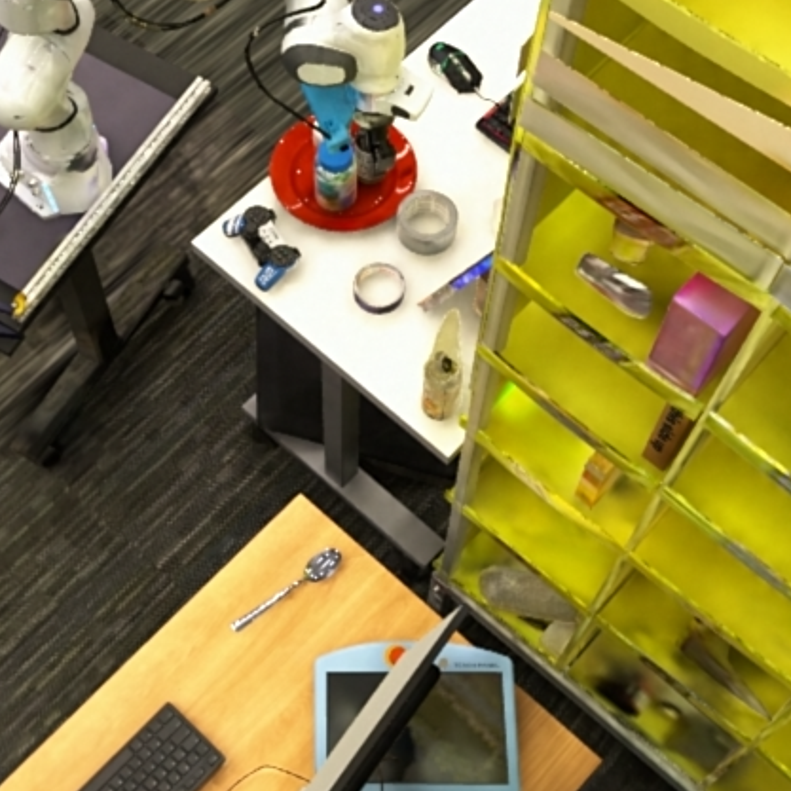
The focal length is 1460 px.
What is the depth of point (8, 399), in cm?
319.6
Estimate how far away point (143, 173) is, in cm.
254.4
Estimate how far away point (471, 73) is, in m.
2.64
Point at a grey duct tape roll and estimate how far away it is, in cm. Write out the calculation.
Location: (420, 241)
Edges: (427, 189), (427, 256)
Apparent span = 256 − 189 = 67 px
Actual span ≈ 11.5 cm
Distance = focal length × actual span ÷ apparent span = 1460 × 11.5 ÷ 67 = 250.6 cm
